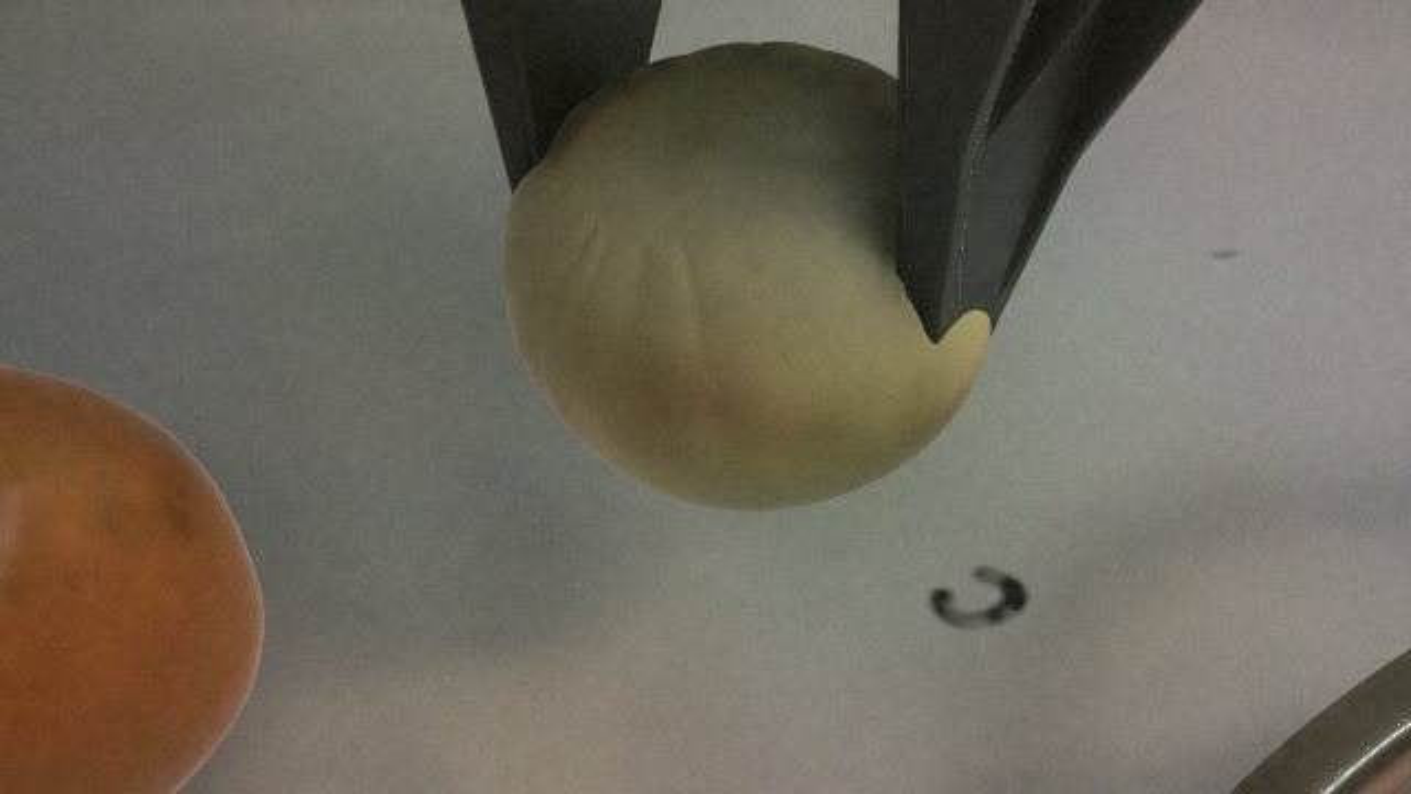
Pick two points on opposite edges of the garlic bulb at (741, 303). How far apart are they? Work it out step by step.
Real size ≈ 4.9 cm
Opposite edges: (648, 64), (819, 502)
Size in pixels = sqrt((819 - 648)^2 + (502 - 64)^2) = 470 px
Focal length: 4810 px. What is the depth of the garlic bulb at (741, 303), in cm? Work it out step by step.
Distance = focal length * real size / size in pixels = 4810 * 4.9 / 470 = 50.1 cm
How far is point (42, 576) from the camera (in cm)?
49.3
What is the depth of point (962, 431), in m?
0.591
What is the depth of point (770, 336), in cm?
48.4
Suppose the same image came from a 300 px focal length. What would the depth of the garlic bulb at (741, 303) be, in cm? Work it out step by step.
Distance = focal length * real size / size in pixels = 300 * 4.9 / 470 = 3.1 cm
